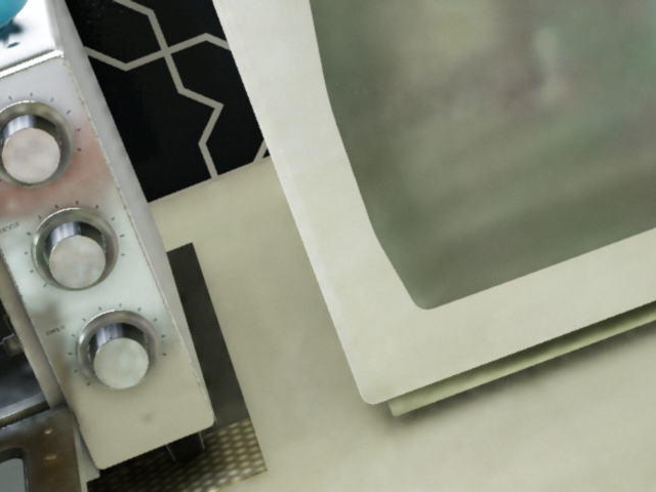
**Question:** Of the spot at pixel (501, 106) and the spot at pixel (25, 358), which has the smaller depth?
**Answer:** the spot at pixel (501, 106)

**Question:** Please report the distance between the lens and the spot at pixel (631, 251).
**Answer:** 39.4 inches

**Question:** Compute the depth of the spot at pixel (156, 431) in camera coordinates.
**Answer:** 40.6 inches

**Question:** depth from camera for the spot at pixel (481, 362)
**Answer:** 40.0 inches

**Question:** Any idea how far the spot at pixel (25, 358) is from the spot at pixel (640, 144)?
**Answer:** 14.8 inches

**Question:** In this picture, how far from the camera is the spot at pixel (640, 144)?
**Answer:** 38.4 inches

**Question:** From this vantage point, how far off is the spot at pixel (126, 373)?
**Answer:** 39.2 inches

